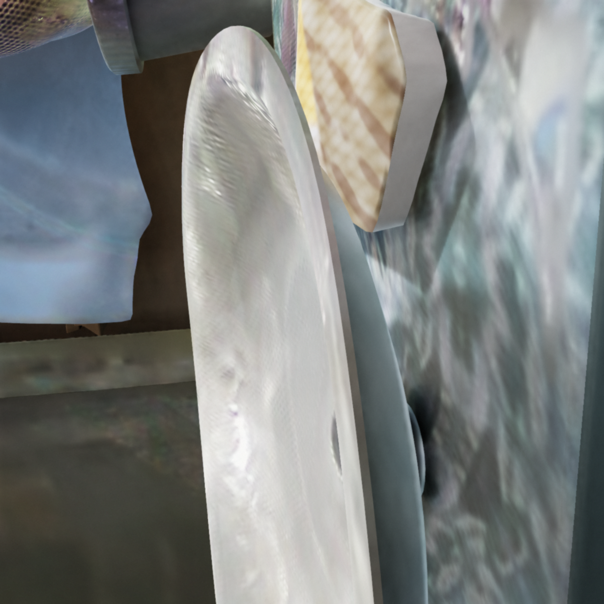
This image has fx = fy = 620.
What is the distance between the camera and the metal pot lid at (x=302, y=283) in centimetres? Answer: 21.6
point (x=104, y=272) or point (x=2, y=39) nearer to camera Answer: point (x=2, y=39)
is point (x=406, y=20) more distant from the lens than point (x=72, y=524)
(Y/N) Answer: N
